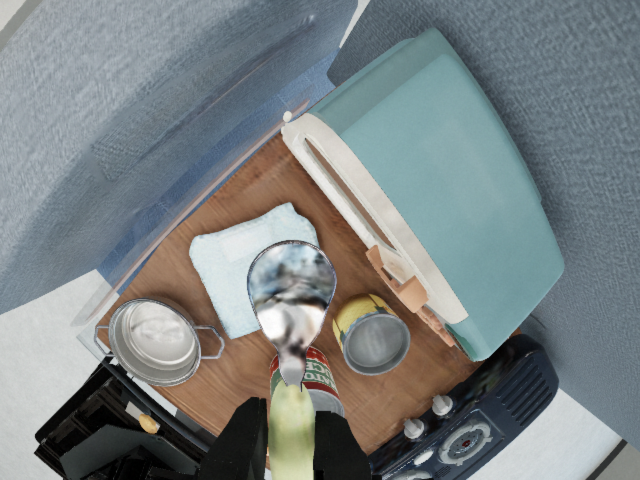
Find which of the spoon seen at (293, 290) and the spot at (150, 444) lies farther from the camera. spot at (150, 444)
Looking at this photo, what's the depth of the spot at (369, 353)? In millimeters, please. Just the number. 296
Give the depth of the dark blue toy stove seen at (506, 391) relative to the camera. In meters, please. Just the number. 0.352
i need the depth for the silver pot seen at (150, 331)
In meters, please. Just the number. 0.306
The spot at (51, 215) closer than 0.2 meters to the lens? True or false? false
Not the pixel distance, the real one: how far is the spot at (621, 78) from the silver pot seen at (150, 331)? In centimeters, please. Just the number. 42.1
